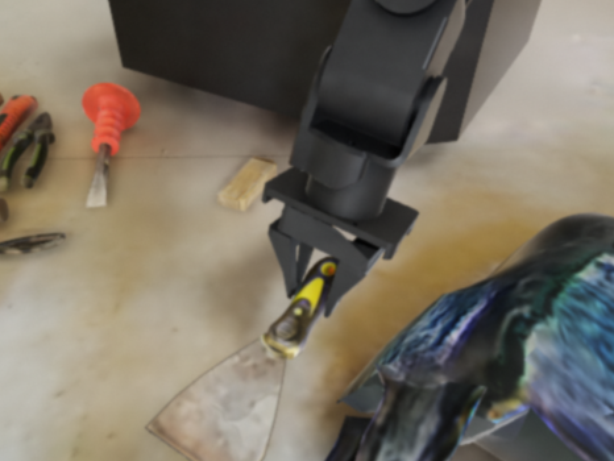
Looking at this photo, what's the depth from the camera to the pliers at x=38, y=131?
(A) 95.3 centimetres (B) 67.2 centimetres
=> (B) 67.2 centimetres
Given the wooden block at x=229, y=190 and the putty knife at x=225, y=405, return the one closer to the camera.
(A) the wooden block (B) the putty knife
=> (B) the putty knife
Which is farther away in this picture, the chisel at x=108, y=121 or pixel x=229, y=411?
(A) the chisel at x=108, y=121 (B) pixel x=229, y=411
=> (A) the chisel at x=108, y=121
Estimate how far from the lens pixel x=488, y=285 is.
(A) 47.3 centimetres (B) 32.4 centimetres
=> (B) 32.4 centimetres
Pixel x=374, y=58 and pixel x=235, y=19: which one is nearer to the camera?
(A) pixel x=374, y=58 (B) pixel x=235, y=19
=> (A) pixel x=374, y=58
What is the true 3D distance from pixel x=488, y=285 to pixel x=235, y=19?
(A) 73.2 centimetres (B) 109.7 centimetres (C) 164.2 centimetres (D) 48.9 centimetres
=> (D) 48.9 centimetres
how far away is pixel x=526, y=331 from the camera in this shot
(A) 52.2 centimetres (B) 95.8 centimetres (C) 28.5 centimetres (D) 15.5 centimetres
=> (C) 28.5 centimetres
